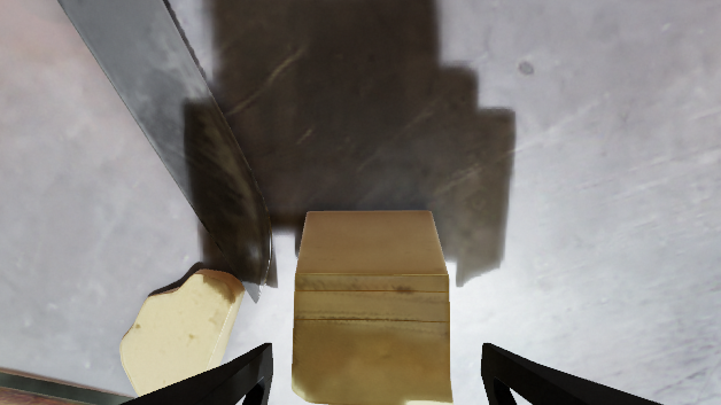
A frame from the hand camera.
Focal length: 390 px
Work out how far the knife at pixel (178, 122) is from the camera's viewpoint.
A. 355 millimeters B. 168 millimeters C. 79 millimeters
Answer: B
Work out how far point (395, 150) is from the camera's viewpoint.
A. 105 millimeters B. 176 millimeters C. 62 millimeters
Answer: B
Work out how far point (472, 164) is from the camera's viewpoint.
A. 285 millimeters B. 178 millimeters
Answer: B
Work out how far point (610, 165) is from the camera's viewpoint.
A. 179 millimeters B. 296 millimeters C. 108 millimeters
Answer: A
